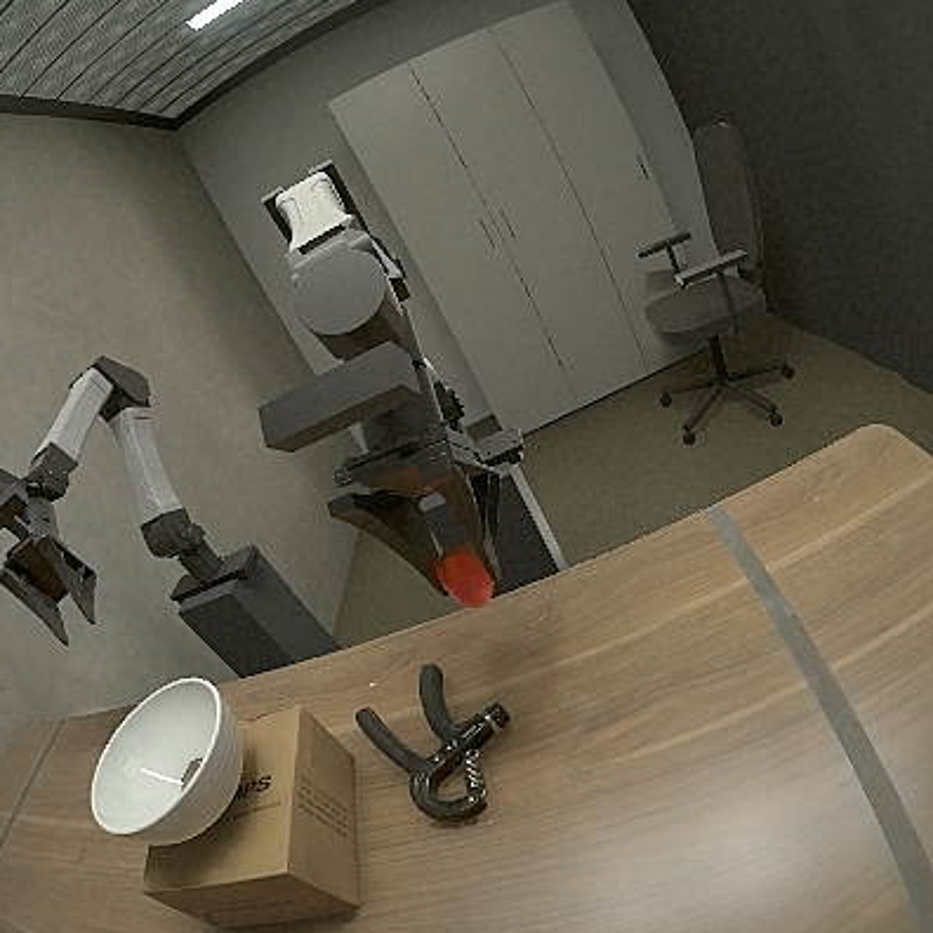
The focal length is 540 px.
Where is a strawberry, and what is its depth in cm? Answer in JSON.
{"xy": [467, 578], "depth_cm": 36.3}
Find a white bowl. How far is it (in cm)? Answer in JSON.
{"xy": [159, 726], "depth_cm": 35.6}
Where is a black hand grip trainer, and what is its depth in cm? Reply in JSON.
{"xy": [432, 766], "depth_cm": 35.5}
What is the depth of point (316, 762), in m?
0.357
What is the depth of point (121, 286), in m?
1.645
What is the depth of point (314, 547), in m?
2.259
